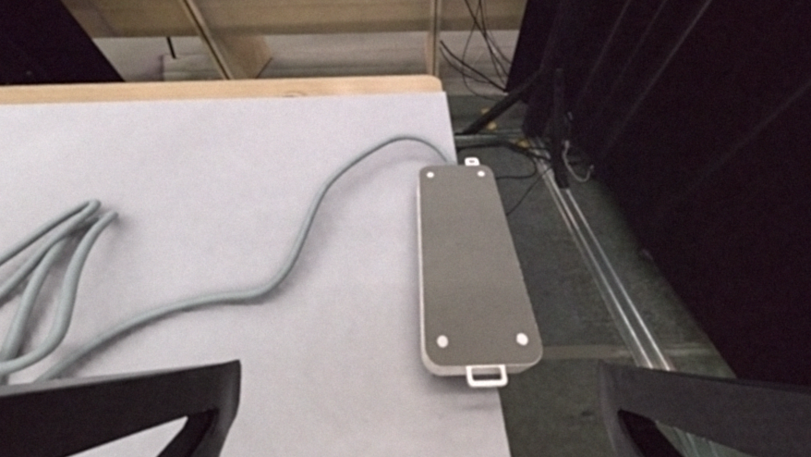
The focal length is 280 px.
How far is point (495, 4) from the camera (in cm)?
138.8
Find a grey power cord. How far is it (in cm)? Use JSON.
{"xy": [46, 253], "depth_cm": 22.5}
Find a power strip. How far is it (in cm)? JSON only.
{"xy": [463, 238], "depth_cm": 21.0}
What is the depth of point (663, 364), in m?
0.711
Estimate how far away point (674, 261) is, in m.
0.831
